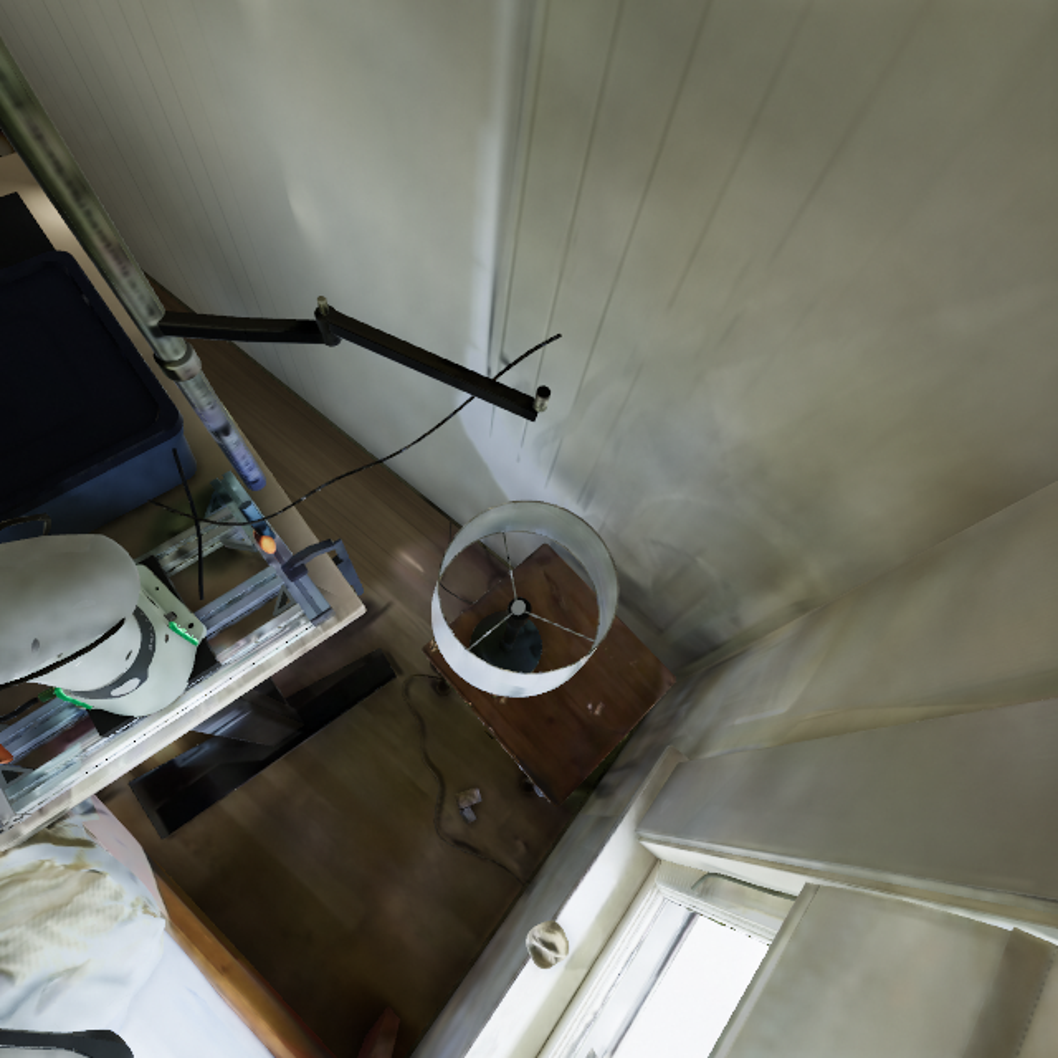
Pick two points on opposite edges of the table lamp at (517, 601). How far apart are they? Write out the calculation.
True size ≈ 30.7 cm
Edge pixels: (460, 675), (582, 519)
Size in the image = √((582 - 460)² + (675 - 519)²) = 198 px
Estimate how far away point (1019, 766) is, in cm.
40.5
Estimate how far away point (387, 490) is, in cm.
200.1
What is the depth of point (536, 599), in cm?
138.5
